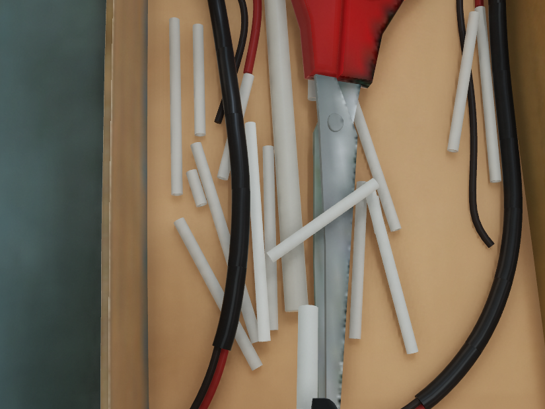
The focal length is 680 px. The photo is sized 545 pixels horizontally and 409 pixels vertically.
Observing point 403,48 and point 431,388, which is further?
point 403,48

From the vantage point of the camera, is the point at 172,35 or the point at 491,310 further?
the point at 172,35

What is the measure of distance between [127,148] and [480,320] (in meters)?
0.116

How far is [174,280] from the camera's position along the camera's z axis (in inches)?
8.37

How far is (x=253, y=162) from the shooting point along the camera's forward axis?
0.709 ft

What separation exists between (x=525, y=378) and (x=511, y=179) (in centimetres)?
6.1

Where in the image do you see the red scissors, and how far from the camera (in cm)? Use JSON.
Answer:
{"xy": [338, 13], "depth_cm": 21.6}

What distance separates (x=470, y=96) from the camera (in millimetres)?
224

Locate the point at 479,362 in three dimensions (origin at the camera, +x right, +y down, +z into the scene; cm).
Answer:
(6.3, 4.8, 20.8)

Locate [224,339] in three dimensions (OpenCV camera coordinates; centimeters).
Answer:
(-1.4, 3.9, 19.9)

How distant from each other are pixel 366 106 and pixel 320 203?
39 millimetres

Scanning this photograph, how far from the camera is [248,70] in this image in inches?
8.84

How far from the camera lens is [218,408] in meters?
0.205

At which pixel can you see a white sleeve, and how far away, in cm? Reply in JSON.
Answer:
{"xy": [394, 221], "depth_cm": 21.3}

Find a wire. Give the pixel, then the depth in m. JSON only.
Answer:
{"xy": [232, 113], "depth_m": 0.214}

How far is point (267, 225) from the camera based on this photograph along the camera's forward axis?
21.3 centimetres

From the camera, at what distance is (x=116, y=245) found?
0.549ft

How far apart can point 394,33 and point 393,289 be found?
8.8 cm

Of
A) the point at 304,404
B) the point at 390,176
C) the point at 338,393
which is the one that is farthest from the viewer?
the point at 390,176

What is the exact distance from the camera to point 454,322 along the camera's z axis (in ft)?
0.690

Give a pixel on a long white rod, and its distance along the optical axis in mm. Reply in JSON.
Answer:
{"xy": [277, 58], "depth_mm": 221}
